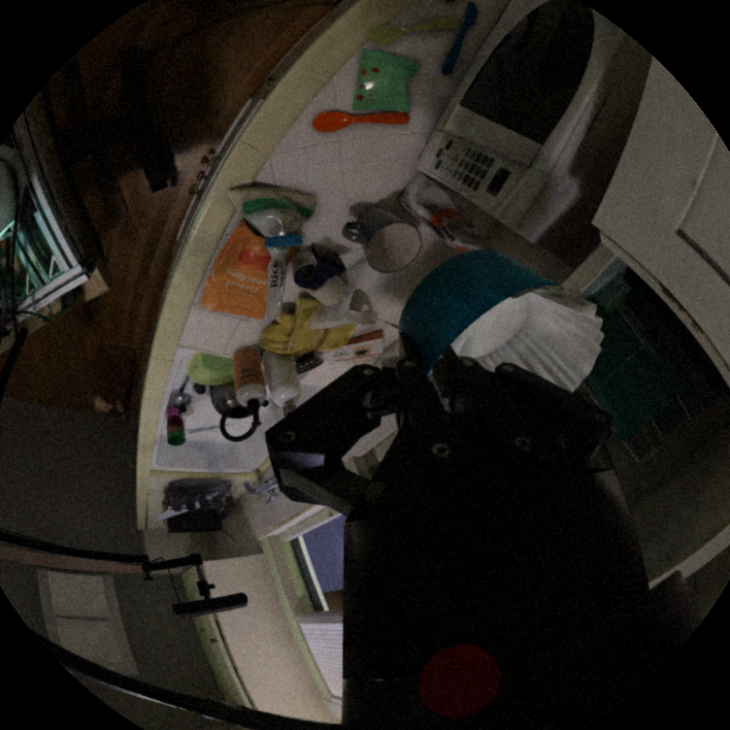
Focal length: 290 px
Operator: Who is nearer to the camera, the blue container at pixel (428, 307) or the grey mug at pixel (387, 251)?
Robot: The blue container is nearer.
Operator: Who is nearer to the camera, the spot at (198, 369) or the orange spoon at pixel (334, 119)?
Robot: The orange spoon at pixel (334, 119) is nearer.
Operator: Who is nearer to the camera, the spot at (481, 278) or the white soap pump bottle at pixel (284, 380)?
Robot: The spot at (481, 278) is nearer.
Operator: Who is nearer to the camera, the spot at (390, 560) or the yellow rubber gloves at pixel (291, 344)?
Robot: The spot at (390, 560) is nearer.
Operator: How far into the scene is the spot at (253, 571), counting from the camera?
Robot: It's about 1.042 m away.
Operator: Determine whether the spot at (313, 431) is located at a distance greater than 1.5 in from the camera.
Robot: Yes.
